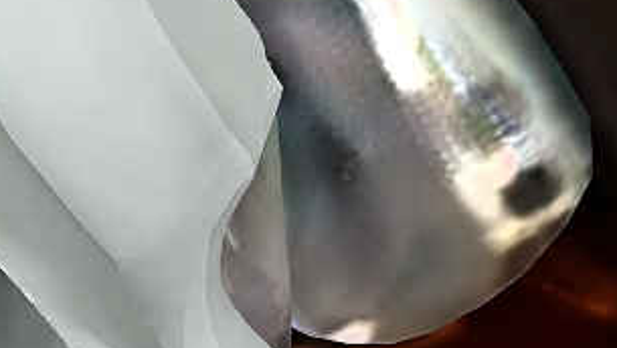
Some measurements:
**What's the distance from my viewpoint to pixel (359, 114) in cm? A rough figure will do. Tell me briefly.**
The picture puts pixel (359, 114) at a depth of 28 centimetres.

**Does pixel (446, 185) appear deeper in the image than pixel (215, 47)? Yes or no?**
yes

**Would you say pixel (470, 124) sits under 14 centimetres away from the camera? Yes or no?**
no

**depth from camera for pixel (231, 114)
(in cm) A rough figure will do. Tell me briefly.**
The camera's distance to pixel (231, 114) comes out to 16 centimetres.

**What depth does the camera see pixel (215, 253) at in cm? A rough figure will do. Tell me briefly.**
Pixel (215, 253) lies at roughly 23 centimetres from the camera.

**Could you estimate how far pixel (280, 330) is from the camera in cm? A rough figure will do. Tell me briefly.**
Looking through the camera, pixel (280, 330) is about 27 centimetres away.

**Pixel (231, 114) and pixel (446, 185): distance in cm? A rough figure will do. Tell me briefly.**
Straight-line distance, pixel (231, 114) to pixel (446, 185): 14 centimetres.

